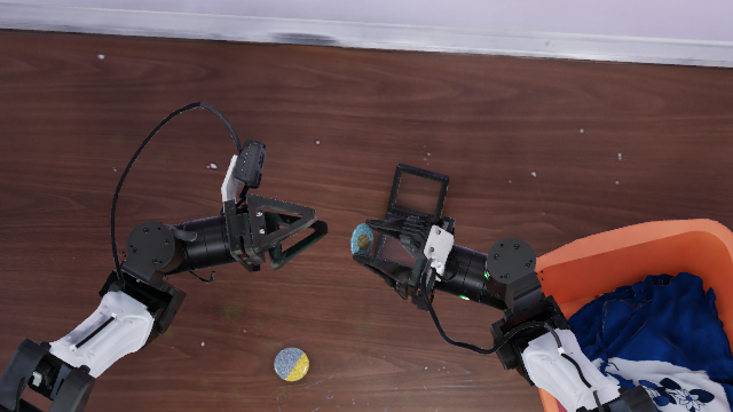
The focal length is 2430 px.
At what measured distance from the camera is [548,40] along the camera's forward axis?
126.03 inches

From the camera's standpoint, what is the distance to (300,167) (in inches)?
123.26

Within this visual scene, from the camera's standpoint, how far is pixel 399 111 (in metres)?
3.154

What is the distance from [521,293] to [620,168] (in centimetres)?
44.1

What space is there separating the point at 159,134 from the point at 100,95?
96mm

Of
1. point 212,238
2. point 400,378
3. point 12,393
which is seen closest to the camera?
point 12,393

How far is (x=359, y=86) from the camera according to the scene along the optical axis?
316.6cm

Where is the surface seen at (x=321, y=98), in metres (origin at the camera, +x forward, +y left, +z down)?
(3.160, 0.059, -0.139)

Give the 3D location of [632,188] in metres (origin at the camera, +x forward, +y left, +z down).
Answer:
(3.119, -0.340, -0.023)

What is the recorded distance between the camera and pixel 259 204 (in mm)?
2775

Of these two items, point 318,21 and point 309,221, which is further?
point 318,21

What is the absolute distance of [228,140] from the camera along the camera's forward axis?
10.313 ft

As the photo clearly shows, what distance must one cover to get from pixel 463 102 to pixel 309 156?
0.694ft

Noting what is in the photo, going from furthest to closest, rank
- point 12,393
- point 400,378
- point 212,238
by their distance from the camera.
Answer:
point 400,378 > point 212,238 > point 12,393

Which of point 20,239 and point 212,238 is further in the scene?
point 20,239

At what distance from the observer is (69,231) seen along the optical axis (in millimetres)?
3105

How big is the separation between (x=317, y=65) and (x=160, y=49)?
20.7 centimetres

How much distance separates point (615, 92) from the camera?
10.372ft

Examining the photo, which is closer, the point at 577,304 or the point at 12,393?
the point at 12,393

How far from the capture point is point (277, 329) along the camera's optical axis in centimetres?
306.3

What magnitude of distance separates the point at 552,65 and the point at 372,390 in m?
0.494

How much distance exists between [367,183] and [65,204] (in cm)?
38.8

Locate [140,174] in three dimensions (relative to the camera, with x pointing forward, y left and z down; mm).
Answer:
(3129, 292, -41)
